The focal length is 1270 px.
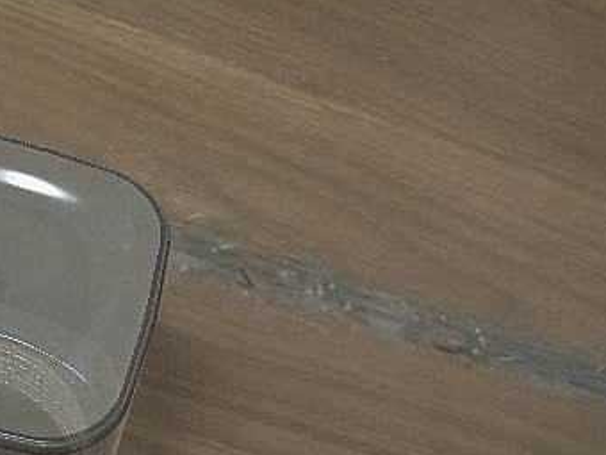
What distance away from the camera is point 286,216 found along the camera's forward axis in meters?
0.501

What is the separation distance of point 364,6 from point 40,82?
15.9 centimetres

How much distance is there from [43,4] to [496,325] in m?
0.228

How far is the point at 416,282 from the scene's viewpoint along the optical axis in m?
0.500

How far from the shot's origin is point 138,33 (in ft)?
1.755

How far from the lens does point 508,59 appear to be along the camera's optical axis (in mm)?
587

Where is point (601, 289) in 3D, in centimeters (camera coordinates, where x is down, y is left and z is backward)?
(2.5, -12.0, -52.4)

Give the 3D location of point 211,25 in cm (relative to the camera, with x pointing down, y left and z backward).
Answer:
(-8.7, 4.0, -54.9)

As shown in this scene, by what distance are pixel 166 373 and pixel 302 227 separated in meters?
0.088

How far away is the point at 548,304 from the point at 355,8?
6.43 inches

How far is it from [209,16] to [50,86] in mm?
83

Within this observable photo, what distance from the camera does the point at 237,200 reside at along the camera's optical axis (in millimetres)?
499

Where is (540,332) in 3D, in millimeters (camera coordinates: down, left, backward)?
(41, -92, -503)

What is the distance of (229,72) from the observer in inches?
21.12

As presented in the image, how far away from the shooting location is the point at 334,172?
1.709 feet

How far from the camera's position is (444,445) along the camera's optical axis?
0.463 meters

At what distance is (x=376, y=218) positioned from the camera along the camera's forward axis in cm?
51.3

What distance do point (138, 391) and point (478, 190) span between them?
0.582 ft
